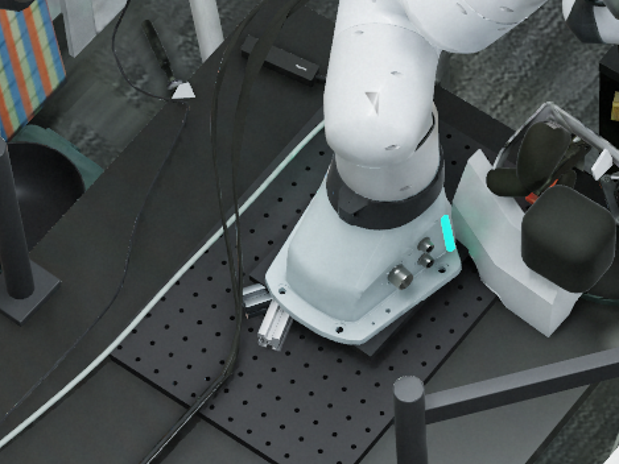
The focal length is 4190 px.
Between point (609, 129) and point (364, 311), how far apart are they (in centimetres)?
92.0

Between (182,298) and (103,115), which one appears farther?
(103,115)

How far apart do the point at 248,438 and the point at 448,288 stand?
0.284 meters

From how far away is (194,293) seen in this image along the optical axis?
15.027 feet

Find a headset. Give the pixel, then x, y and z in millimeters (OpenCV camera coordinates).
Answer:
(565,249), at (270, 19, 4405)

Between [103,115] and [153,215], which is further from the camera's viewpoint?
[103,115]

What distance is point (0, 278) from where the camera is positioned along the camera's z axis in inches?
181.04

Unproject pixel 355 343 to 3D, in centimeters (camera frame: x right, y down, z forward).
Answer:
(5.0, 12.0, 449.9)

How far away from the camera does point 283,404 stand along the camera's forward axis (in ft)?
14.765

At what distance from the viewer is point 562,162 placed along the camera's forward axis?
4617 mm

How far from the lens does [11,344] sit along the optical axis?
179.80 inches

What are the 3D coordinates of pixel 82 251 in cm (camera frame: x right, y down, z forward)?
(-25.1, 2.1, 462.8)

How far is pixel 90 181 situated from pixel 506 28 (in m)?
1.502

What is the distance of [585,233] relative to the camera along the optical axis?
4.404 metres

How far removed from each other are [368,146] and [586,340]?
45.6 centimetres

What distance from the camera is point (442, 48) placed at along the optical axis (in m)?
4.181

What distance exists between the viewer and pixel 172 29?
19.299ft
